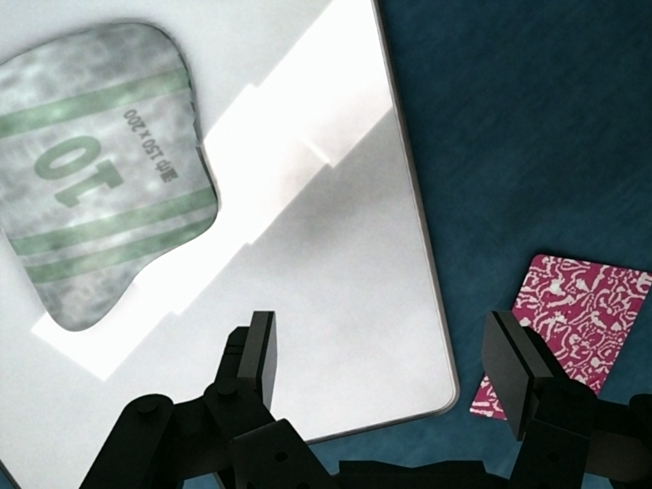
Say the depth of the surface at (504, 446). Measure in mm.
Around 264 millimetres
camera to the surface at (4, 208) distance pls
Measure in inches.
Around 7.6 inches
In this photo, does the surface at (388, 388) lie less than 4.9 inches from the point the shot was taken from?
Nope
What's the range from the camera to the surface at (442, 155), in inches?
Around 8.0 inches
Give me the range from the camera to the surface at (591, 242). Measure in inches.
Around 8.6 inches
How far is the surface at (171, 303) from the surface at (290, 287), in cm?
Around 5.1 centimetres
